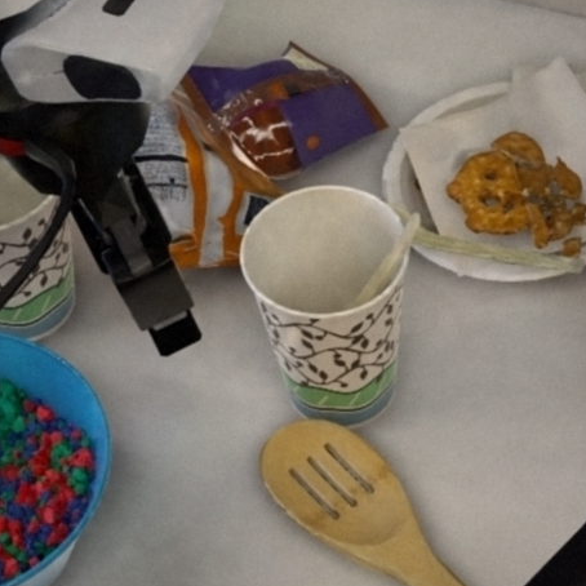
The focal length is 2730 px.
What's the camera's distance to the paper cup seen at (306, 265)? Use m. about 1.46 meters
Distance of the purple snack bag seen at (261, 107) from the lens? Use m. about 1.57 meters
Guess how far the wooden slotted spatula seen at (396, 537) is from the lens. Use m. about 1.41 meters
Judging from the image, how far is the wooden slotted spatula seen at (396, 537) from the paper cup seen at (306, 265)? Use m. about 0.16 meters
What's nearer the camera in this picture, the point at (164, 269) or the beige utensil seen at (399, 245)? the point at (164, 269)
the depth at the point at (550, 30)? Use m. about 1.65 meters
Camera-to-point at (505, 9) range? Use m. about 1.66 meters
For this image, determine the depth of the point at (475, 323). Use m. about 1.51 meters
